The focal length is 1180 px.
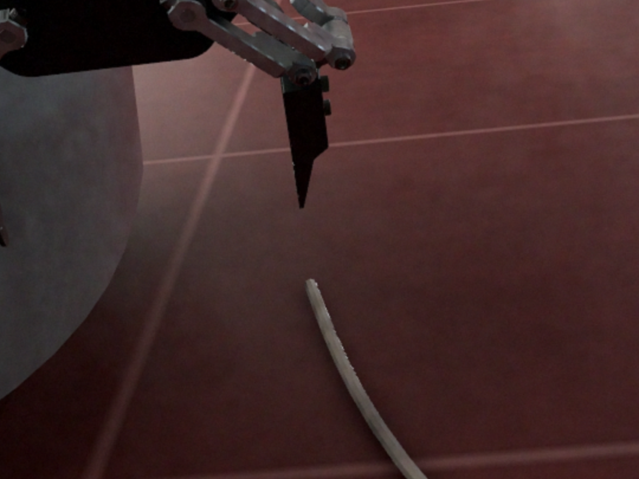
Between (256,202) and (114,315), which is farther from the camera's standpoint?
(256,202)

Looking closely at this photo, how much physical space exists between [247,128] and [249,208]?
16.4 cm

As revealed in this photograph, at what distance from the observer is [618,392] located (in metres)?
0.516

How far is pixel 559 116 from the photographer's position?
85.2 cm

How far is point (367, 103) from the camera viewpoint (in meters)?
0.934

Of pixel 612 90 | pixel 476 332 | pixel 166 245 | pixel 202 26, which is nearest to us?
pixel 202 26

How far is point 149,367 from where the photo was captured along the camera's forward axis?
59.1cm

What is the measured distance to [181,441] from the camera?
0.526 m

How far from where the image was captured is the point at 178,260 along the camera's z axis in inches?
27.69

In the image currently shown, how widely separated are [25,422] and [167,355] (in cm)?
7.8

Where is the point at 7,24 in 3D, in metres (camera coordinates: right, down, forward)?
(-0.089, -0.062, 0.341)

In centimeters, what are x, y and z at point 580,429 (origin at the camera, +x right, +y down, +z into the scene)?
(11.0, 8.0, 49.4)

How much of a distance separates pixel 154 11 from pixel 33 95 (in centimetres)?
13.2

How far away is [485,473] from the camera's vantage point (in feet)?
1.559

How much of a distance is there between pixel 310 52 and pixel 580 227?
1.164 ft

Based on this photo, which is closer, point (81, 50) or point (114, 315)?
point (81, 50)

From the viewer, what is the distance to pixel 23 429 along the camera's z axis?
552 mm
